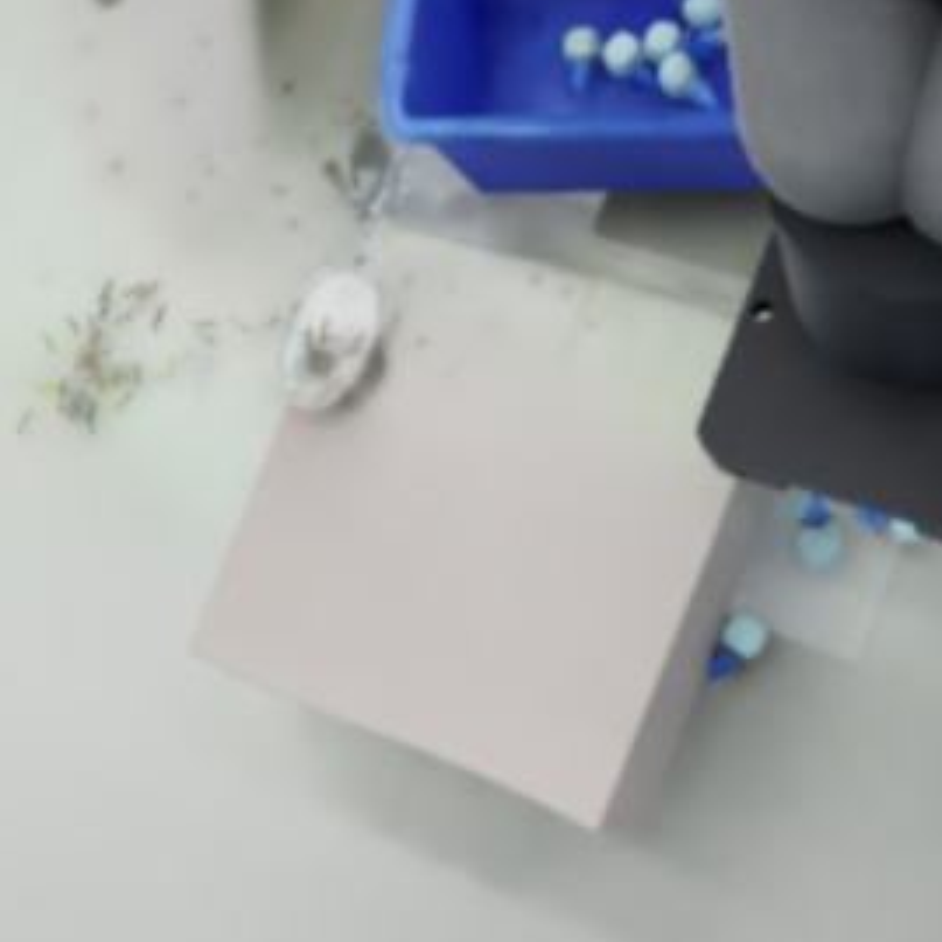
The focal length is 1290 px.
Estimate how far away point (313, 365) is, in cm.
39.9
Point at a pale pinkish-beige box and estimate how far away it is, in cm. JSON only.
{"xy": [520, 597], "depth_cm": 37.3}
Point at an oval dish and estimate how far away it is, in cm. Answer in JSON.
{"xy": [351, 313], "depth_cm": 39.7}
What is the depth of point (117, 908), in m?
0.464
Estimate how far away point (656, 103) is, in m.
0.440
